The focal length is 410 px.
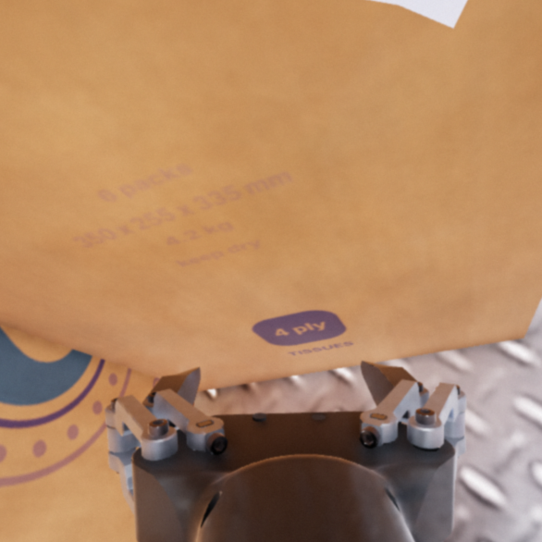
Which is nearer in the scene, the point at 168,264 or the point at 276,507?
the point at 276,507

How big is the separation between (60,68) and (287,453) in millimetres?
111

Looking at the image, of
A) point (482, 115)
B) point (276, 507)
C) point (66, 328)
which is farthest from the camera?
point (66, 328)

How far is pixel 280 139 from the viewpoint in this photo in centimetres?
11.0

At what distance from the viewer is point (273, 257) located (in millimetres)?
164

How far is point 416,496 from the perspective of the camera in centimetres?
10.1

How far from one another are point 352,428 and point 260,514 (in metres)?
0.062

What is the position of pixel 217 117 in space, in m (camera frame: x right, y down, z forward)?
(-0.013, -0.039, 0.103)

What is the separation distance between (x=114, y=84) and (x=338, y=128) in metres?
0.055

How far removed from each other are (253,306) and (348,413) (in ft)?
0.268

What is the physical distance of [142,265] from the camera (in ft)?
0.539

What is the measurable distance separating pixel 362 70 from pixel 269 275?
0.099 meters

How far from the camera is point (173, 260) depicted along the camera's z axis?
0.531 ft

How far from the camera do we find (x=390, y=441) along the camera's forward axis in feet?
0.382

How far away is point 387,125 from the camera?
108 mm

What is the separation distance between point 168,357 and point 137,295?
95mm

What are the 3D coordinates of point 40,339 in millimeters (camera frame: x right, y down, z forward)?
(-130, 39, 230)

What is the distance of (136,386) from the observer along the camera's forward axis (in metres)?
0.293

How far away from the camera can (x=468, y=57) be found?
92 millimetres

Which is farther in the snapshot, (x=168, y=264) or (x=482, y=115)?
(x=168, y=264)

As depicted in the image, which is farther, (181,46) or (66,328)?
(66,328)

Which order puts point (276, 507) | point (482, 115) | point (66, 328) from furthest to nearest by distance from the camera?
1. point (66, 328)
2. point (482, 115)
3. point (276, 507)

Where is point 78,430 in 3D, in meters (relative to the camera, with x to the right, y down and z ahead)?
(-0.113, 0.094, 0.238)
